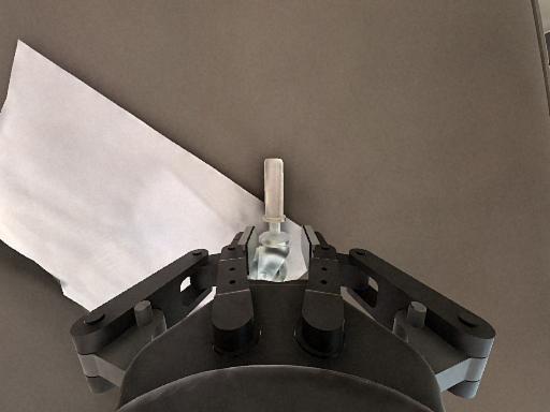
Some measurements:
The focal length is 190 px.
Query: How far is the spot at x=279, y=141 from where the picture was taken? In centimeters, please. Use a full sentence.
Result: The spot at x=279, y=141 appears at a camera distance of 16 cm.
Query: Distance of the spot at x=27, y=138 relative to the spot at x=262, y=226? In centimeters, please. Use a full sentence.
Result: The distance from the spot at x=262, y=226 to the spot at x=27, y=138 is 22 cm.
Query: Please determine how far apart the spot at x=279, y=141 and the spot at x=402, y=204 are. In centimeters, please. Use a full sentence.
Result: In the real scene, the spot at x=279, y=141 and the spot at x=402, y=204 are separated by 12 cm, point to point.
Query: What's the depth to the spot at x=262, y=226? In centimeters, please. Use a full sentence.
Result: Along the camera's viewing axis, the spot at x=262, y=226 is 18 cm out.
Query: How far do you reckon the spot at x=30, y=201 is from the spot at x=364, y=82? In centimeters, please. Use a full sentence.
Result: The straight-line distance between the spot at x=30, y=201 and the spot at x=364, y=82 is 32 cm.
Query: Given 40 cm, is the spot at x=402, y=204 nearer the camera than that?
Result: Yep.
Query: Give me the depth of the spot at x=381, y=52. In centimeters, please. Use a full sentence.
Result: The photo places the spot at x=381, y=52 at a depth of 14 cm.
